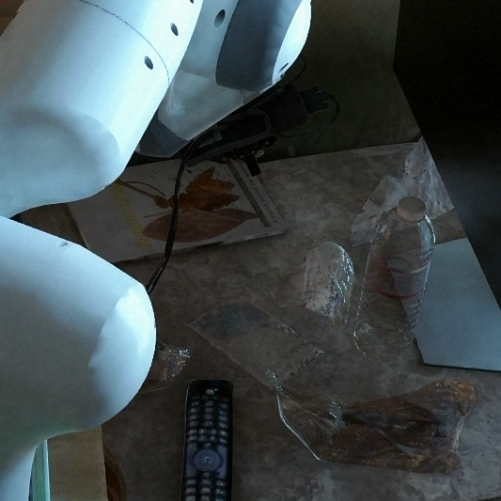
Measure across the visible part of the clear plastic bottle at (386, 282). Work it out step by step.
Real size ≈ 6.6 cm
Endpoints: (363, 278), (425, 291)
Size in pixels = √((425 - 363)² + (291 - 278)²) = 63 px
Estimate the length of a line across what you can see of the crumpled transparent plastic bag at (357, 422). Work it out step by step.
Real size ≈ 18.4 cm
Endpoints: (281, 419), (461, 428)
Size in pixels = √((461 - 281)² + (428 - 419)²) = 180 px
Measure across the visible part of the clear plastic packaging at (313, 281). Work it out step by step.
Real size ≈ 7.7 cm
Endpoints: (304, 309), (328, 241)
Size in pixels = √((328 - 304)² + (309 - 241)²) = 72 px
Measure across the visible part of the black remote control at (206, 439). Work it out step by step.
Real size ≈ 4.7 cm
Endpoints: (184, 439), (233, 441)
Size in pixels = √((233 - 184)² + (441 - 439)²) = 49 px
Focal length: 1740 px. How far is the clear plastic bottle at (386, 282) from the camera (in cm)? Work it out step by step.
Distance from the camera = focal length · real size / size in pixels = 1740 · 6.6 / 63 = 182.3 cm
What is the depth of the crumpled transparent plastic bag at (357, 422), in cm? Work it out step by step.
Distance from the camera = focal length · real size / size in pixels = 1740 · 18.4 / 180 = 177.9 cm
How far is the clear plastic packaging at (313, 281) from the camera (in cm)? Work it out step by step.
Distance from the camera = focal length · real size / size in pixels = 1740 · 7.7 / 72 = 186.1 cm
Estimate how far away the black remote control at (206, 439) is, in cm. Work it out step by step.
Distance from the camera = focal length · real size / size in pixels = 1740 · 4.7 / 49 = 166.9 cm
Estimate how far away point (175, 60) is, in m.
1.14
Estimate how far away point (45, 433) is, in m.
1.03
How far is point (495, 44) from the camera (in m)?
1.72
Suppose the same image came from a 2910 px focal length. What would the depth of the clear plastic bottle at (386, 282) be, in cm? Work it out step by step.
Distance from the camera = focal length · real size / size in pixels = 2910 · 6.6 / 63 = 304.9 cm
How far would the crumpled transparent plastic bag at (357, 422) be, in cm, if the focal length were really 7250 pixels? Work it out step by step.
Distance from the camera = focal length · real size / size in pixels = 7250 · 18.4 / 180 = 741.1 cm
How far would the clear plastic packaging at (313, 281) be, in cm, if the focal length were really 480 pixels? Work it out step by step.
Distance from the camera = focal length · real size / size in pixels = 480 · 7.7 / 72 = 51.3 cm
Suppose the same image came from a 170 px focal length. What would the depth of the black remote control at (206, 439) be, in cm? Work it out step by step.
Distance from the camera = focal length · real size / size in pixels = 170 · 4.7 / 49 = 16.3 cm
